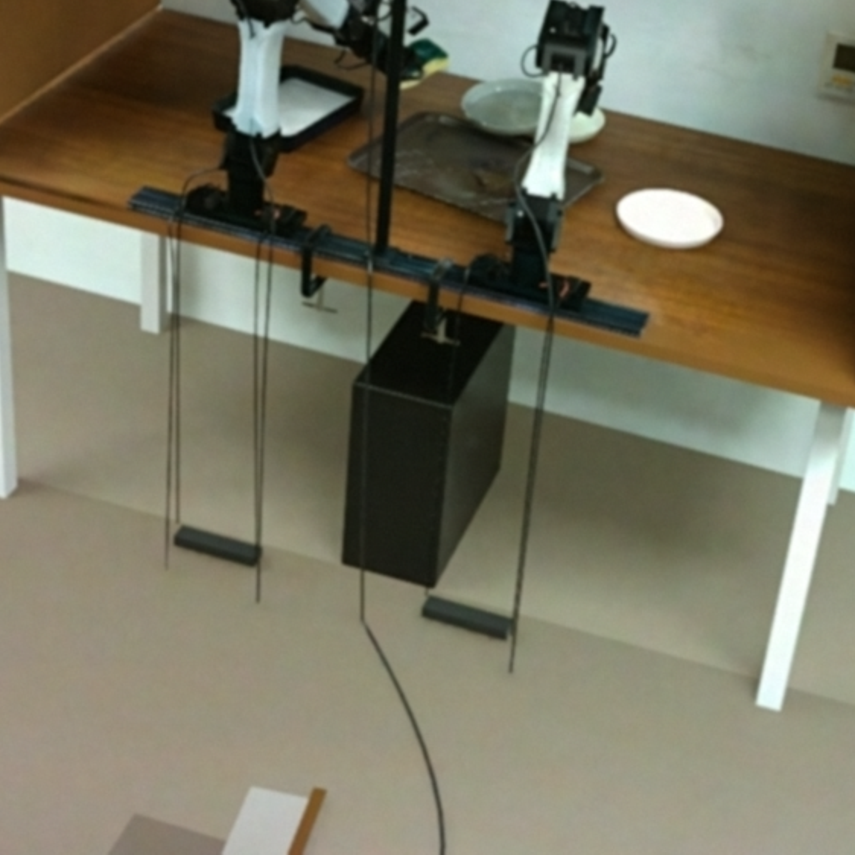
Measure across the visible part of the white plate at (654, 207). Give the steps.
Real size ≈ 17.8 cm
Opposite edges: (620, 219), (720, 219)
Size in pixels = 720 - 620 = 100 px
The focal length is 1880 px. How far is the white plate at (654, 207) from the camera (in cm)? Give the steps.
Distance from the camera = focal length × real size / size in pixels = 1880 × 17.8 / 100 = 334.6 cm
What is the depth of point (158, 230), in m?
3.14
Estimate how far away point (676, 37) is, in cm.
360.1
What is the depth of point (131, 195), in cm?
319.9
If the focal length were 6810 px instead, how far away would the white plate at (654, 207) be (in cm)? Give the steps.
Distance from the camera = focal length × real size / size in pixels = 6810 × 17.8 / 100 = 1212.2 cm
